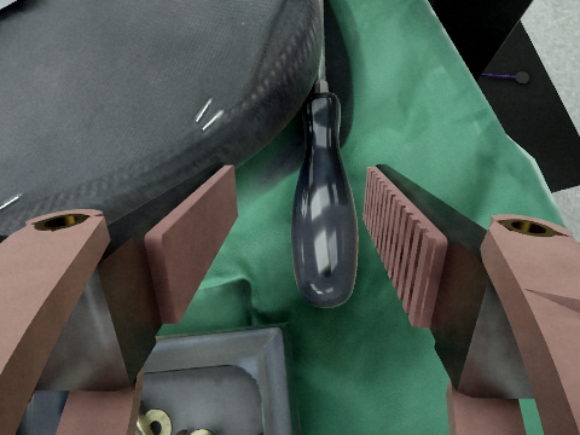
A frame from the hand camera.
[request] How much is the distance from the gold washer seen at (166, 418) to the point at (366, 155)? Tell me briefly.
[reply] About 17.6 cm apart.
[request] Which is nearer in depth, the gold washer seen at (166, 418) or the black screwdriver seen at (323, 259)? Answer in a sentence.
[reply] Pretty sure it's the black screwdriver.
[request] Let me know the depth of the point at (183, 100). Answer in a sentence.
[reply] That's 13.8 cm.
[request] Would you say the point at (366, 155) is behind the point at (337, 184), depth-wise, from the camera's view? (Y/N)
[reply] Y
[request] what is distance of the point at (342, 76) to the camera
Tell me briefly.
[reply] 18.3 cm or so.
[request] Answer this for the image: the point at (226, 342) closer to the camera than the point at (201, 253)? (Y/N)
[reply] N
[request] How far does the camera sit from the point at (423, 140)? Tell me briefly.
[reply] About 16.7 cm.
